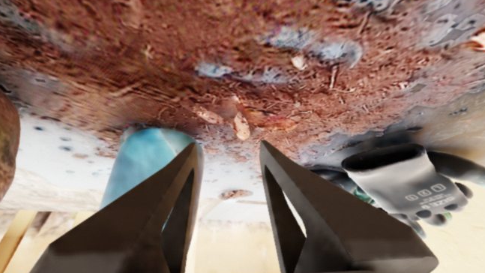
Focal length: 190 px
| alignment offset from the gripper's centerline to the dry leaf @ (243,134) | 17 millimetres right and 36 millimetres down |
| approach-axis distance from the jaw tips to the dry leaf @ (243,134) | 62 millimetres |
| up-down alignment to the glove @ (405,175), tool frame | 85 millimetres down |
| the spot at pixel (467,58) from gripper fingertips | 162 millimetres |
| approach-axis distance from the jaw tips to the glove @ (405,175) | 47 millimetres |
